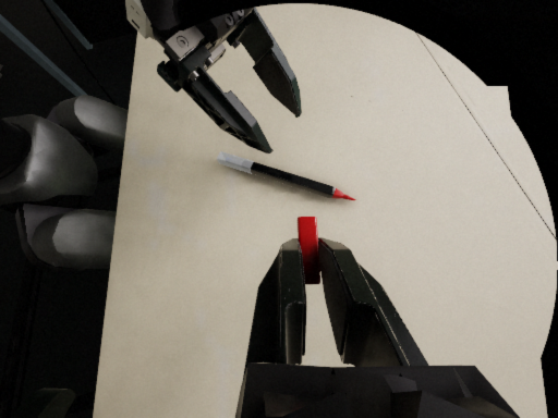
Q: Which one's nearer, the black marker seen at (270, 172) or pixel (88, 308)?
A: black marker seen at (270, 172)
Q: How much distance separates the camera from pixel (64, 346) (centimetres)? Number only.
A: 87.4
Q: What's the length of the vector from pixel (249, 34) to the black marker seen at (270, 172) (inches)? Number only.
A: 4.2
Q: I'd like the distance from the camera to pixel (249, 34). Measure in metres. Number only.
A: 0.148
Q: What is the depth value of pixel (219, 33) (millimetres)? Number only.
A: 108
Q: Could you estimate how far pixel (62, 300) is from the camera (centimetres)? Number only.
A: 94.0
